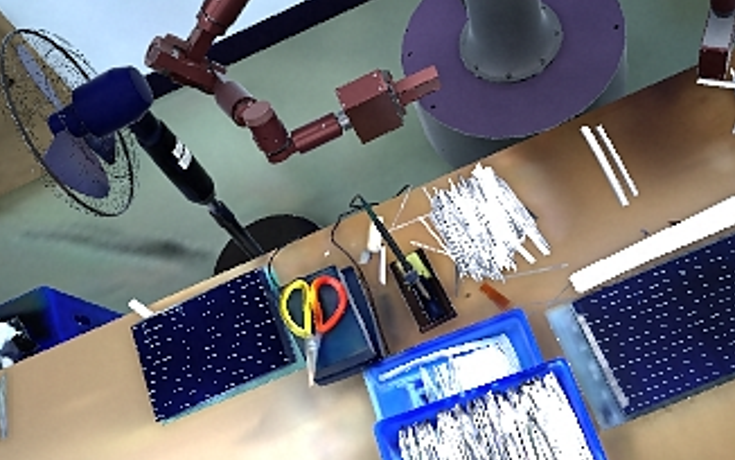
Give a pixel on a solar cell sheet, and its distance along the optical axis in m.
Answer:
(659,355), 1.650 m

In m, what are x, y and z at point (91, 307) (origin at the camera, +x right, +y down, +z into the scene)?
(-0.711, 0.200, 2.526)

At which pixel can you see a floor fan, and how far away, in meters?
(113, 86), 1.885 meters

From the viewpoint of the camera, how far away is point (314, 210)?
2.825 metres

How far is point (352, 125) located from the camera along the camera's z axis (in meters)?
1.749

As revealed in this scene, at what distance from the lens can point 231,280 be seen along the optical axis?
1.920 meters

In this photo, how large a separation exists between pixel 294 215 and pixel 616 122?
3.863 ft

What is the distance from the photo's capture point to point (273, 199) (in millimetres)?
2874

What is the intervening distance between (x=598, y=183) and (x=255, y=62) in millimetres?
1541

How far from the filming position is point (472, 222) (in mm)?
1859

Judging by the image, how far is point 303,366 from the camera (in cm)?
182.3

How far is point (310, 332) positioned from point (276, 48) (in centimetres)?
156.0

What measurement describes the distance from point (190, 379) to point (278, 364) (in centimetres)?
17.5

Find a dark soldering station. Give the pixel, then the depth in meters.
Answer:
(341, 364), 1.730 meters

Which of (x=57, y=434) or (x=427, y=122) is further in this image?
(x=427, y=122)

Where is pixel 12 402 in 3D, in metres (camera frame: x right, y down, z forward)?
(-0.710, 0.345, 1.948)

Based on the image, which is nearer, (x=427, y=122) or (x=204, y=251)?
(x=427, y=122)

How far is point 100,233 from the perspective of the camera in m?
2.977

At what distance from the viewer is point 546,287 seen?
5.832 ft

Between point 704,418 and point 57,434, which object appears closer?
point 704,418
